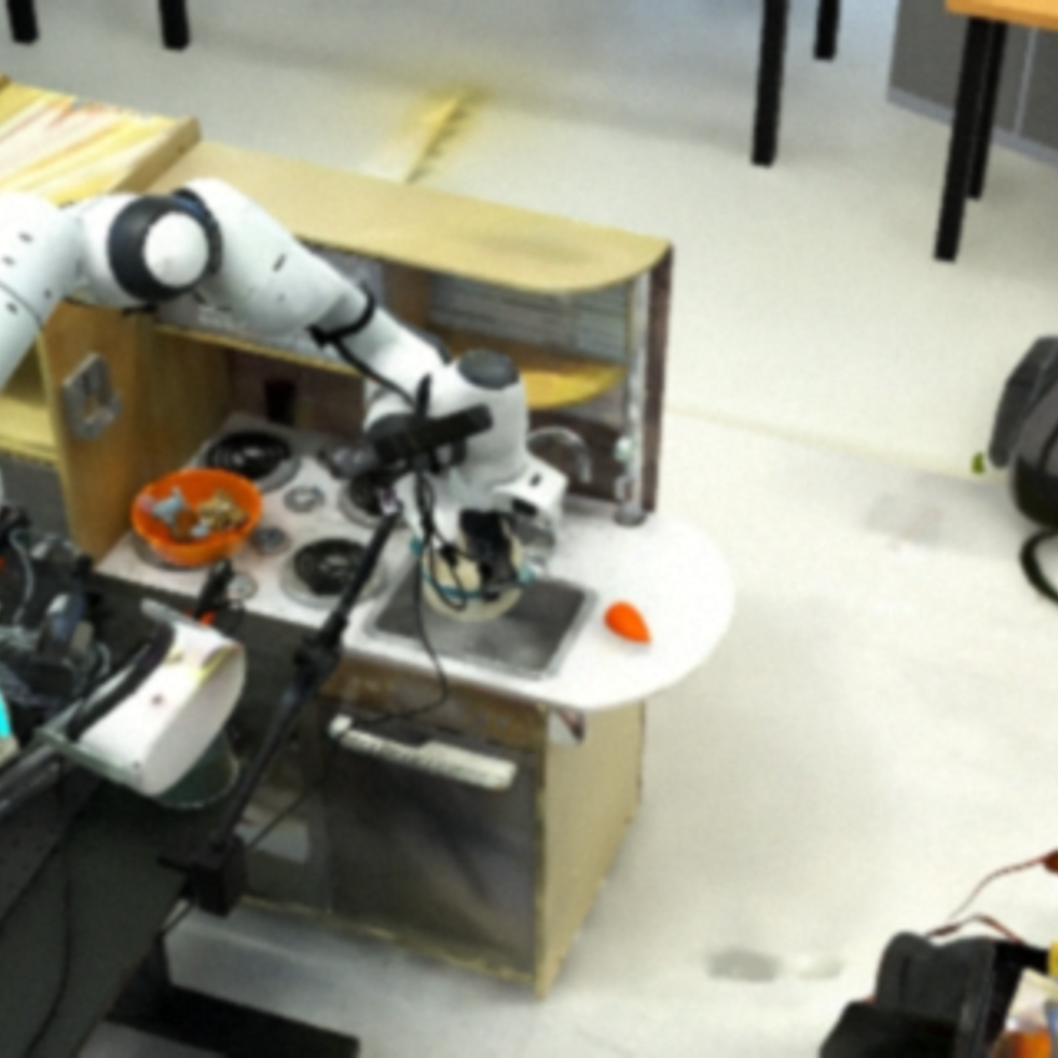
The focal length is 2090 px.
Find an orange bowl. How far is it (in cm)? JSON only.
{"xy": [243, 490], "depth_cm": 266.8}
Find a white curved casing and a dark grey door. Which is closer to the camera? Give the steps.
White curved casing: pixel (173, 682), depth ≈ 204.1 cm
Dark grey door: pixel (421, 785), depth ≈ 265.0 cm
Compare the depths: 204.1 < 265.0
Closer: white curved casing
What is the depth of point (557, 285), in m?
2.403
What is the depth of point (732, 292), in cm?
423.2
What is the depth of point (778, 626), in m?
3.453
